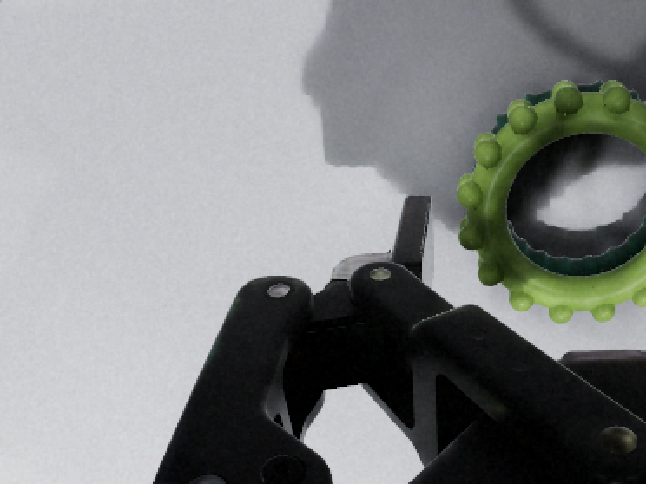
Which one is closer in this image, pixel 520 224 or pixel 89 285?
pixel 520 224

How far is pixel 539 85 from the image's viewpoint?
15.6 cm

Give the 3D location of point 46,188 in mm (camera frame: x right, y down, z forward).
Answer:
(-100, -17, 211)

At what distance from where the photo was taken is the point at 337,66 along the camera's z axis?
16.7cm

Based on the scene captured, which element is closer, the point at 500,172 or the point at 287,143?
the point at 500,172

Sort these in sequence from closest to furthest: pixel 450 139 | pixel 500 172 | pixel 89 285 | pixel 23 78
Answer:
pixel 500 172
pixel 450 139
pixel 23 78
pixel 89 285

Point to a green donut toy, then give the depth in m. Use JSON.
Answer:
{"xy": [502, 264], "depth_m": 0.158}

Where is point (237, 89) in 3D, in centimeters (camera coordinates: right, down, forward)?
(-2.6, -4.3, 17.7)

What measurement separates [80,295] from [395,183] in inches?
5.14

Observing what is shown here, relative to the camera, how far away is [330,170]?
0.596 feet

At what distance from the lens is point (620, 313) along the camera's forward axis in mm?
182

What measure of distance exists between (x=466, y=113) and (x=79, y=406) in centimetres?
20.9

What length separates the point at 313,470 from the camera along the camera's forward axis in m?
0.08

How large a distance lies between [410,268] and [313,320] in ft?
0.07

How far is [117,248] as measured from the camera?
215 millimetres

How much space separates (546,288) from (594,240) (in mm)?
28

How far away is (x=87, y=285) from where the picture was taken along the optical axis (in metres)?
0.23

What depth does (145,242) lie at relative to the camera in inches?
8.27
